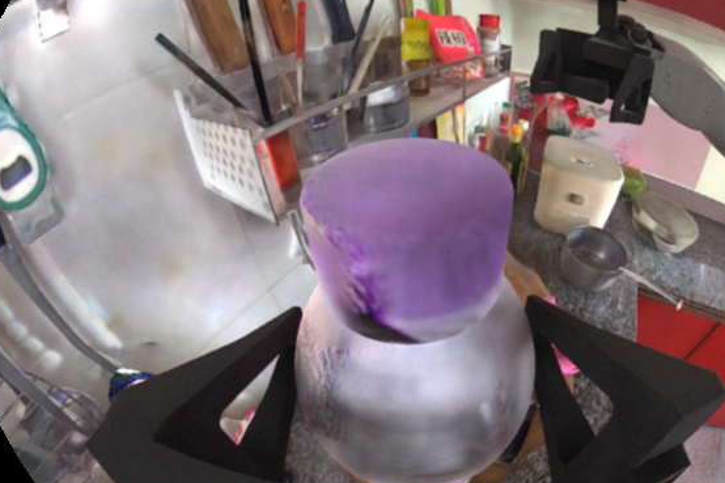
how far is the green peeler off the gripper centerline, left or right?
Answer: left 22.7 cm
find the forward offset of the knife at (284,33) from the fingertips along the tool axis
Answer: 22.2 cm
Forward gap along the tool axis between gripper tips and the green peeler?
Answer: 0.6 cm
